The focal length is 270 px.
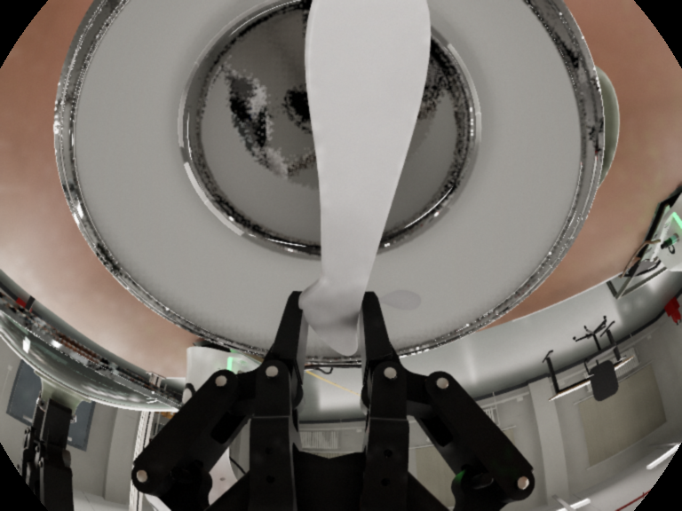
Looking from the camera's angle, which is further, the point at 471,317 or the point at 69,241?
the point at 69,241

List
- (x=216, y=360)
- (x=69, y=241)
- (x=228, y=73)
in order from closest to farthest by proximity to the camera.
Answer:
(x=228, y=73), (x=69, y=241), (x=216, y=360)

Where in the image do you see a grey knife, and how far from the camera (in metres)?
(361,121), 0.053 metres

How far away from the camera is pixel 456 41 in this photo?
10.9 cm

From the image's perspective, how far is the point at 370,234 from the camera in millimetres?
80

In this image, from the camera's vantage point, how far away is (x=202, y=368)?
458 mm

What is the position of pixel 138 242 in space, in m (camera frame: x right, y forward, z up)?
(-0.121, 0.128, 0.008)

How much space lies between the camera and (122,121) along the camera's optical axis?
0.087m

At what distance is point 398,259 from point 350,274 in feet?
0.473

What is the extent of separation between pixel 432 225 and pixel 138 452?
1.225 meters

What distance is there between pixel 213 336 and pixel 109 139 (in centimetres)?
13.9

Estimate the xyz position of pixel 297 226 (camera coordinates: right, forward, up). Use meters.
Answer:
(-0.039, 0.237, 0.026)

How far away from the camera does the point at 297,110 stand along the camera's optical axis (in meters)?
0.159

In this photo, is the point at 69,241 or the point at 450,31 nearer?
the point at 450,31

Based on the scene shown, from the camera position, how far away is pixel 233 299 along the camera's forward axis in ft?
0.629

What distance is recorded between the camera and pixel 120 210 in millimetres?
110

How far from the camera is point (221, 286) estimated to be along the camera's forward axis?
189mm

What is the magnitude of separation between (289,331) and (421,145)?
15.4 centimetres
